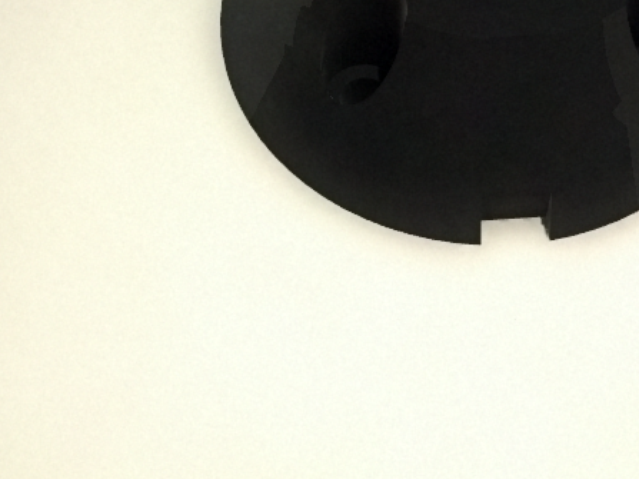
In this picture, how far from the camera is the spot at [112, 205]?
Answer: Around 0.167 m.
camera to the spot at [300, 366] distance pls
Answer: Around 0.155 m.
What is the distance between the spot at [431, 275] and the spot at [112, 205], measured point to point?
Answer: Around 0.042 m.
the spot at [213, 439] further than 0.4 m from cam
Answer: No.
